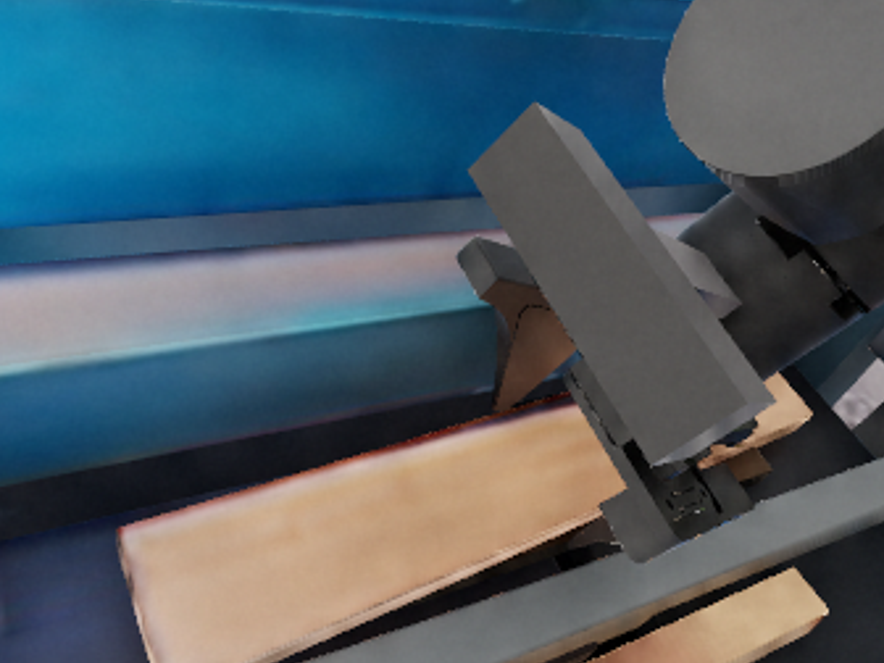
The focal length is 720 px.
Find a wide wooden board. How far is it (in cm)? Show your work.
Location: (345, 516)
Opposite edges: (347, 457), (397, 607)
Size in pixels = √((397 − 347)² + (607 − 457)²) = 158 px
Real size ≈ 6.3 cm
Depth = focal length × real size / size in pixels = 720 × 6.3 / 158 = 28.7 cm
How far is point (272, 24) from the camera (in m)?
0.29
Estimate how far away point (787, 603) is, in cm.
31.8
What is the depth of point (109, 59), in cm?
26.9
